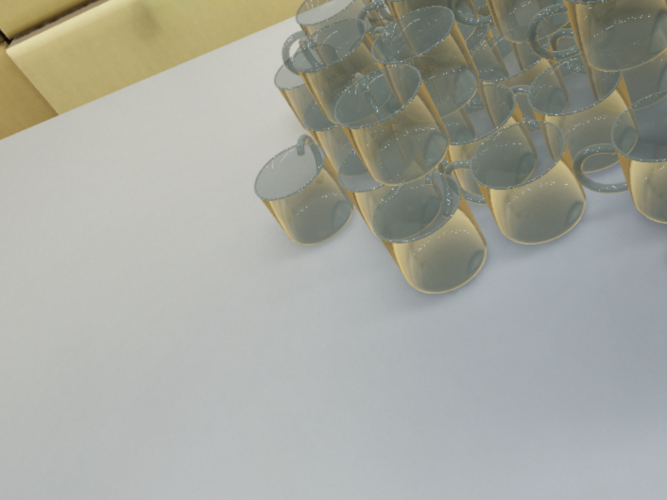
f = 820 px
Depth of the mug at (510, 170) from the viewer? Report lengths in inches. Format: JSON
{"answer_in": 19.6}

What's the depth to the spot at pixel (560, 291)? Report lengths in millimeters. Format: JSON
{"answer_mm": 444}

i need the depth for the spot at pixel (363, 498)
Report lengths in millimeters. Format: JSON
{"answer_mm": 413}

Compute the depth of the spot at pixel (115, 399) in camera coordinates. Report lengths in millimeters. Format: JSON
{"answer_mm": 558}

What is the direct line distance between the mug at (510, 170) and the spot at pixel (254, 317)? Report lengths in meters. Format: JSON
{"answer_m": 0.192}

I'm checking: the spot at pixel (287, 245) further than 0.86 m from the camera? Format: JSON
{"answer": false}

